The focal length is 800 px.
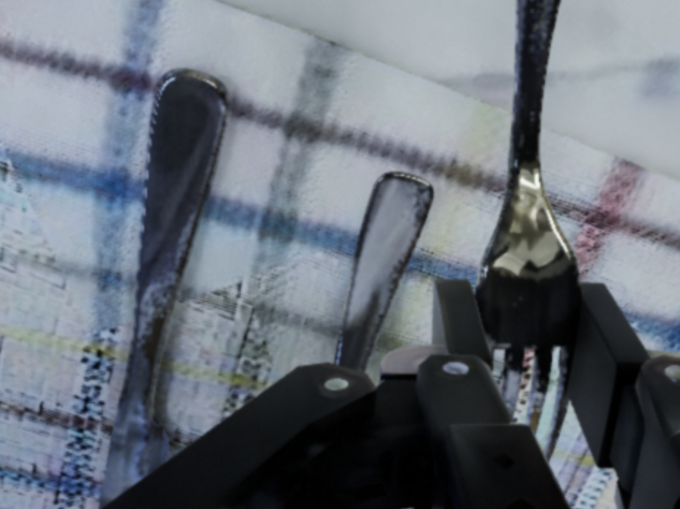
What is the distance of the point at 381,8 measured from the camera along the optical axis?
0.663ft

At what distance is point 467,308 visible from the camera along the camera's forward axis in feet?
0.490

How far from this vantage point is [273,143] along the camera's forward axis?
0.215 metres

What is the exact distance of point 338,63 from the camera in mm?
205

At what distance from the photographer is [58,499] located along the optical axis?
27.6 cm

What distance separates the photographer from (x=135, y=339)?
0.786ft

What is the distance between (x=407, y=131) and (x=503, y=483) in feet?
0.454

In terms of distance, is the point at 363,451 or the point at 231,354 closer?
the point at 363,451

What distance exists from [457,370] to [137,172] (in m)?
0.127

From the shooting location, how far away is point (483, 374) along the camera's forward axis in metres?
0.120

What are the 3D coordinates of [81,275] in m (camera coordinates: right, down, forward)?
(-0.074, 0.006, 0.235)

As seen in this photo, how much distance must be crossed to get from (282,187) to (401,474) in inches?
4.49

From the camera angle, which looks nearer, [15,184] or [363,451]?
[363,451]

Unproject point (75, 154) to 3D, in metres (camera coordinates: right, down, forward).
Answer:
(-0.069, -0.026, 0.217)

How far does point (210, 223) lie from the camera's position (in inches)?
8.91

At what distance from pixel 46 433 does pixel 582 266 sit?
0.583 ft

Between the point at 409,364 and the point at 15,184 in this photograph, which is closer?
the point at 409,364

